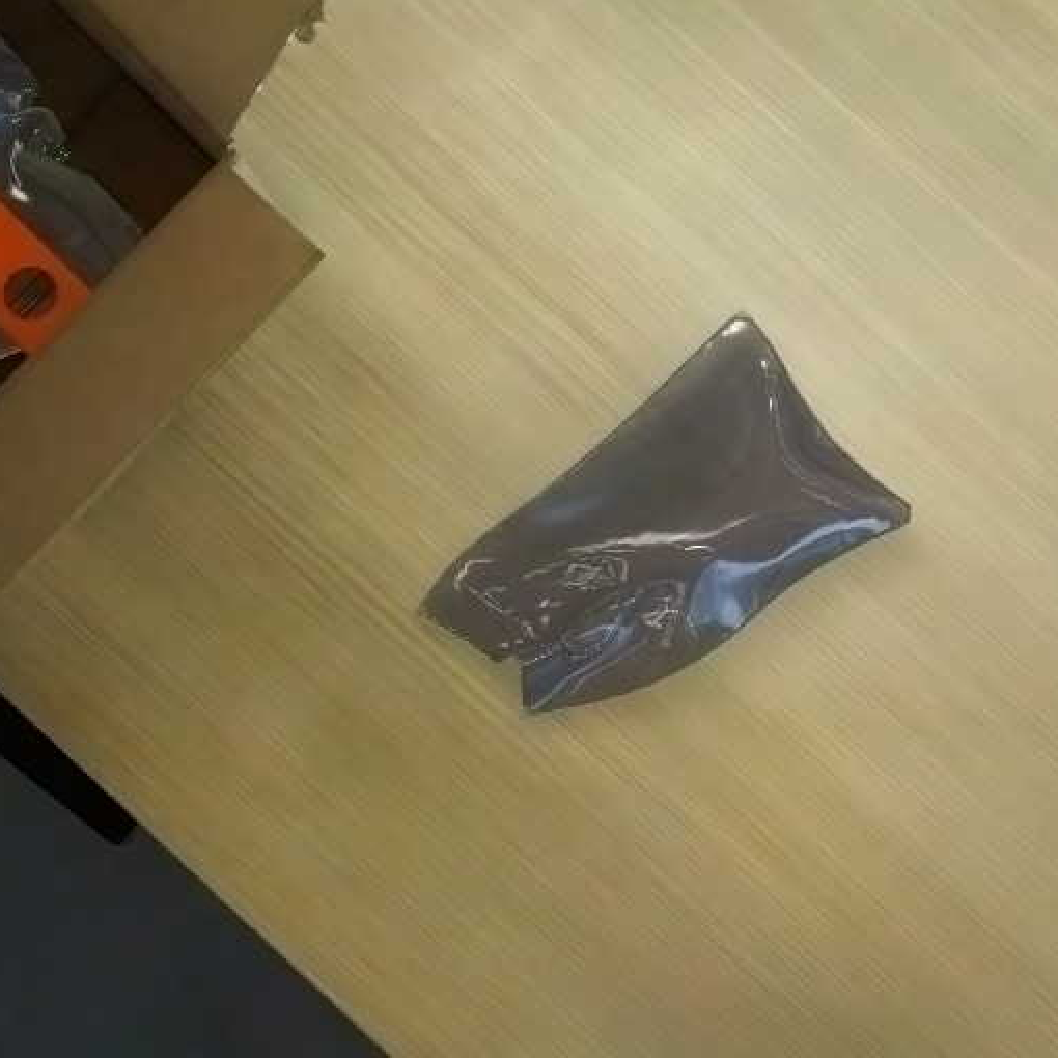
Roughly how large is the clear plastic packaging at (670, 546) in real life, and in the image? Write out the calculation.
Real span ≈ 16.2 cm
Endpoints: (521, 673), (819, 420)
Span in pixels = sqrt((819 - 521)^2 + (673 - 420)^2) = 391 px
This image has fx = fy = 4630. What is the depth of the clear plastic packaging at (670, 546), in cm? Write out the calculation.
Depth = focal length * real span / span in pixels = 4630 * 16.2 / 391 = 191.8 cm
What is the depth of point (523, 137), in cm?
196.9
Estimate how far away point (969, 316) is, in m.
1.957
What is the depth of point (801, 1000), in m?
1.920
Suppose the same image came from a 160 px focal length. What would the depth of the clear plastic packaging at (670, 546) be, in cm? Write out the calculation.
Depth = focal length * real span / span in pixels = 160 * 16.2 / 391 = 6.6 cm
